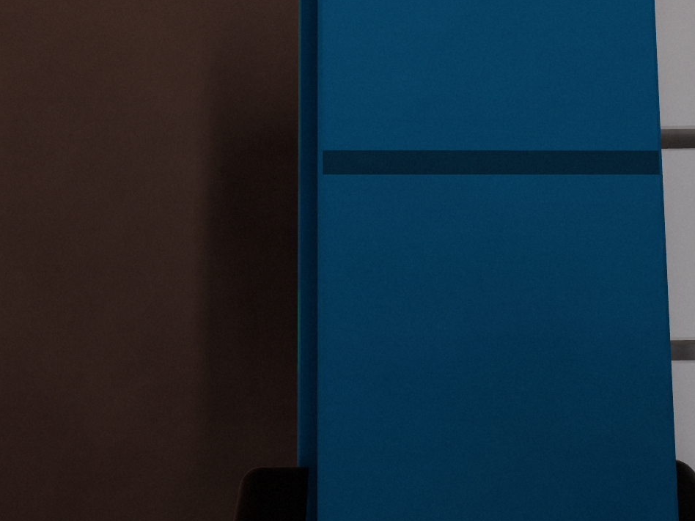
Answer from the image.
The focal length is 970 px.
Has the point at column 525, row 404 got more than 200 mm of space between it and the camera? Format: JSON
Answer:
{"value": false}
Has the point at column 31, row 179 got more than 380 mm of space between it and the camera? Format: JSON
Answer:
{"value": false}
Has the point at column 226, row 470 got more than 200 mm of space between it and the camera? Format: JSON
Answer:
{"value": false}
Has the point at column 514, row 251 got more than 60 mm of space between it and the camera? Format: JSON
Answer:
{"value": true}
